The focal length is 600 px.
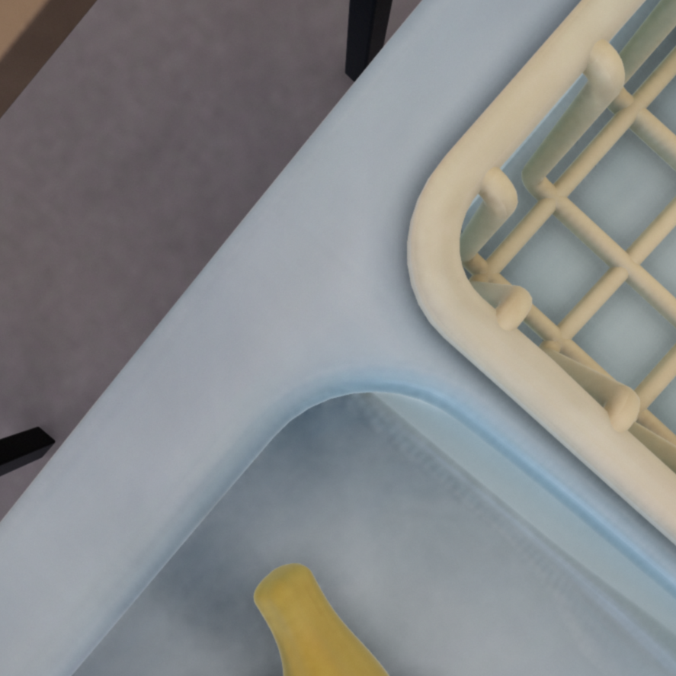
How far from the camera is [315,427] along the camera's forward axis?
163 mm

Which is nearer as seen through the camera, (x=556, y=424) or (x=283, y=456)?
(x=556, y=424)

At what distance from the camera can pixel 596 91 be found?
0.345 feet

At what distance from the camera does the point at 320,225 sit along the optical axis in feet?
0.354

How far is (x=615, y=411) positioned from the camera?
102mm

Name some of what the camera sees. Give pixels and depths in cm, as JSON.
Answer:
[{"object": "yellow dish rack", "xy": [560, 395], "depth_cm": 10.0}]

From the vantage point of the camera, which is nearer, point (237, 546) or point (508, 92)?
point (508, 92)

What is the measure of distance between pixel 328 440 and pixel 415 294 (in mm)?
70

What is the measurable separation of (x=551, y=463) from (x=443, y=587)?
0.073m

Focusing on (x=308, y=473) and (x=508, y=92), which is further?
(x=308, y=473)

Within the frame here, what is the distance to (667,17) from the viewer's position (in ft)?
0.403

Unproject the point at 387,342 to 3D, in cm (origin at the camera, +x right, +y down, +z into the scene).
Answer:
(0.9, 0.1, 10.8)

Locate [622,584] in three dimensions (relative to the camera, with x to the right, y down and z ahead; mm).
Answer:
(69, 60, 142)

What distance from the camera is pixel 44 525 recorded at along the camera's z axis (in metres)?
0.108

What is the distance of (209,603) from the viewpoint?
164 millimetres

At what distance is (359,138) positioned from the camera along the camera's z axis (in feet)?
0.354

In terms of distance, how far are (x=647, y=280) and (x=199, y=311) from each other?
0.113 meters

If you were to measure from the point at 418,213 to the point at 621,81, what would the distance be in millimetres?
40
